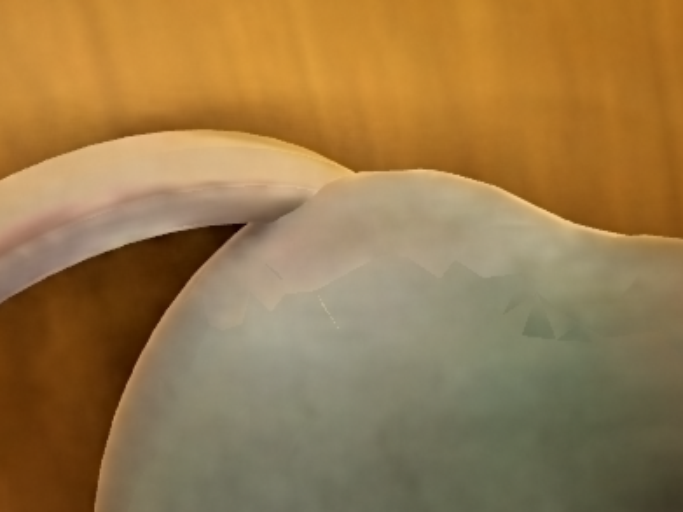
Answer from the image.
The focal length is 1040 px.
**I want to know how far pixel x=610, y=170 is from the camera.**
4.5 inches

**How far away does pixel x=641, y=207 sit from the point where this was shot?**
4.5 inches

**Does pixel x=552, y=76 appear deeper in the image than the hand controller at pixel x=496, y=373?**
Yes

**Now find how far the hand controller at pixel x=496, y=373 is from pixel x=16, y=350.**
2.4 inches

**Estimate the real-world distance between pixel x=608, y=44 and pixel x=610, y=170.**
0.5 inches

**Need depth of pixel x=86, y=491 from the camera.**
4.8 inches

